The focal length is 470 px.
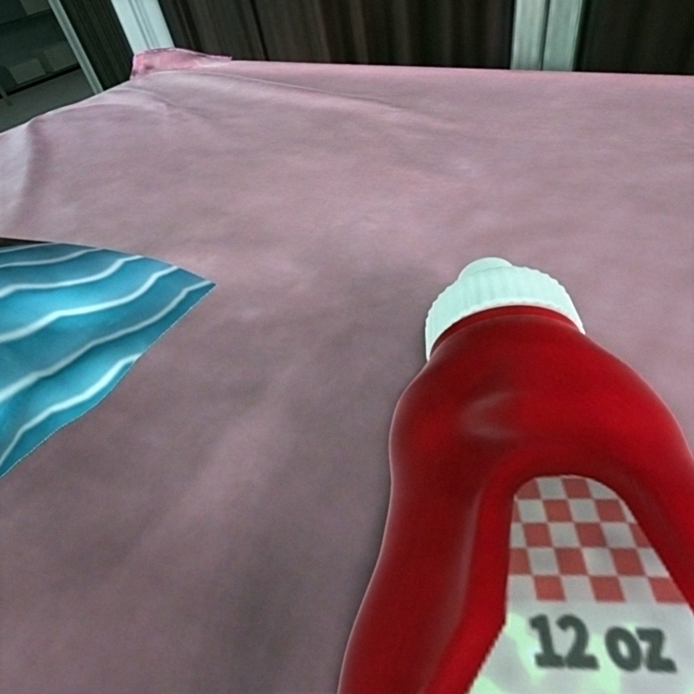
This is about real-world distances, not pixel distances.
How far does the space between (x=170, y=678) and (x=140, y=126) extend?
0.431 meters

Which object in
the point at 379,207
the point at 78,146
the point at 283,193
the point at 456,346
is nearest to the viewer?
the point at 456,346

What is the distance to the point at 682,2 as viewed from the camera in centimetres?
30.4

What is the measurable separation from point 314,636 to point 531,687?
5.8 centimetres

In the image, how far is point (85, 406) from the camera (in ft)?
0.213

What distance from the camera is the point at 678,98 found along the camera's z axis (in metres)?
0.267

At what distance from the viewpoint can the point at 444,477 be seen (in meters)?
0.084

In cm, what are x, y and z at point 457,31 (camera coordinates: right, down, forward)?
(9.0, -25.7, 38.3)

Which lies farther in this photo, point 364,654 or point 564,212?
point 564,212

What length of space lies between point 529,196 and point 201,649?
215 millimetres

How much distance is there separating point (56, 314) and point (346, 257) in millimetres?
144

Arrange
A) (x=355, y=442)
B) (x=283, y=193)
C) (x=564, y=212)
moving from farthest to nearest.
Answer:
(x=283, y=193) → (x=564, y=212) → (x=355, y=442)

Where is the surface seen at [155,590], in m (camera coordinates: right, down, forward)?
(-0.048, 0.061, 0.119)

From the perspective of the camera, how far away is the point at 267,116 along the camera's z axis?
0.372 meters

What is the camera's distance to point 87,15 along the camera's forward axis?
3.093 feet

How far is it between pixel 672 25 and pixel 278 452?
0.382 metres

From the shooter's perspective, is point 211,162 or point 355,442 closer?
point 355,442

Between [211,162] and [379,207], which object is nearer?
[379,207]

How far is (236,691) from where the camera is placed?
0.329 feet

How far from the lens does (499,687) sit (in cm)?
6.1

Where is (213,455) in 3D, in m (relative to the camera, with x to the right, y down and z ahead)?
(-0.041, 0.033, 0.146)

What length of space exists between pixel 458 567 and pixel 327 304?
0.130 meters

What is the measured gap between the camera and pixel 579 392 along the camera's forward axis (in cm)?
8.9
